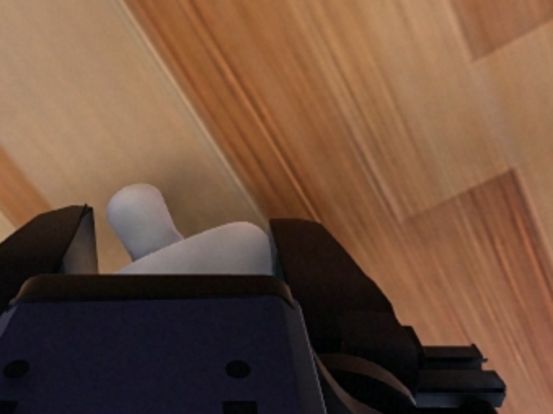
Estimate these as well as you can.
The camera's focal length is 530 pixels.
Compute the depth of the spot at pixel x=299, y=276 in camera coordinates.
Its depth is about 0.092m.
hey which is further back, the spot at pixel x=398, y=356 or the spot at pixel x=176, y=359
That's the spot at pixel x=398, y=356.
State how much farther from the camera the spot at pixel x=149, y=211 is than the spot at pixel x=354, y=361.
0.046m behind.
Give the depth of the spot at pixel x=7, y=391 relative to the camera.
Depth: 0.037m.
Could you work out the distance between the spot at pixel x=176, y=359 and the spot at pixel x=48, y=224?
Best guess: 0.071m.
At what distance from the camera does the spot at pixel x=48, y=224 appear?
About 0.101m.
If I drew a straight line from the spot at pixel x=398, y=356 to the spot at pixel x=354, y=361, how long would it be?
About 0.010m.
Find the distance between the spot at pixel x=149, y=211 and the spot at pixel x=299, y=276.
Roughly 0.041m in a straight line.
